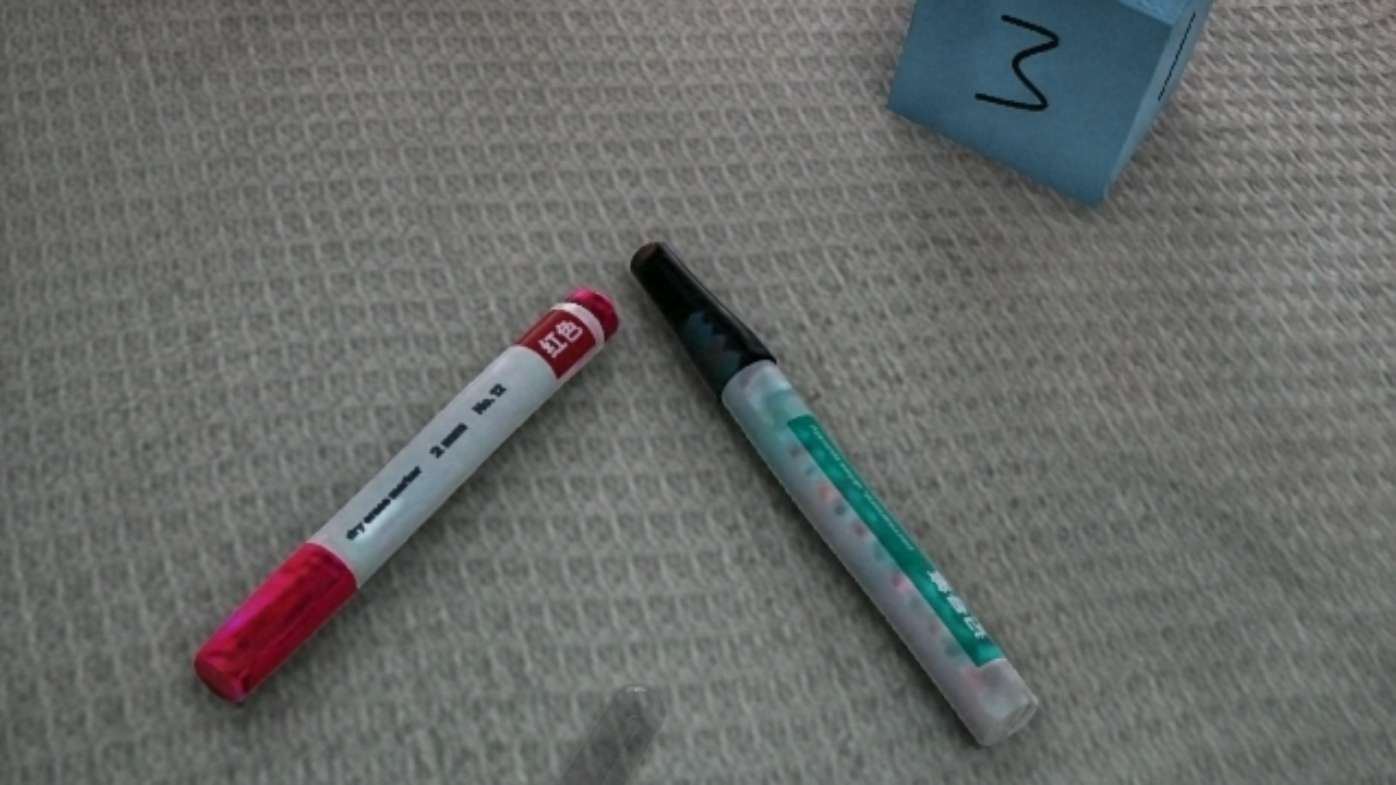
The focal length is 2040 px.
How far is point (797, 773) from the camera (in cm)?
46.0
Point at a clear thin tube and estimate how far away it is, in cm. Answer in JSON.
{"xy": [629, 714], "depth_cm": 44.7}
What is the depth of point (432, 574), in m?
0.48
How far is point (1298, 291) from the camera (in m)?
0.58
